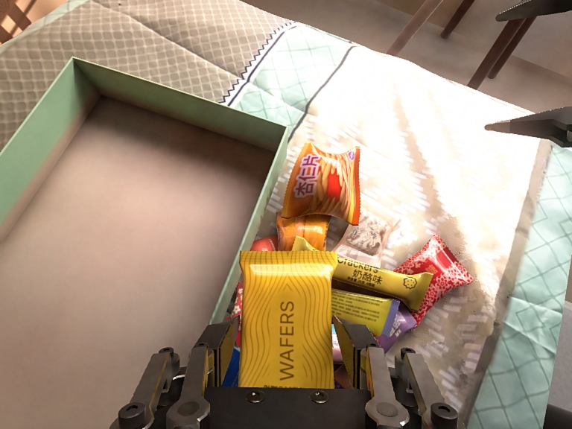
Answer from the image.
Could you figure out which of the stool at (515, 27) and the yellow wavy biscuit packet at (294, 286) is farther away?
stool
Need depth of the surface at (45, 203) from the camera. Measure in meters.
0.292
Which of these two is further from the camera: the red floral packet at (437, 250), the surface at (43, 11)?
surface at (43, 11)
Which one is closer up, the surface at (167, 131) or the surface at (551, 116)?
surface at (551, 116)
which one closer to camera, the surface at (304, 383) or the surface at (52, 393)?
surface at (304, 383)
Find the distance between the surface at (248, 369) and the camera. Measure in meters.
0.170
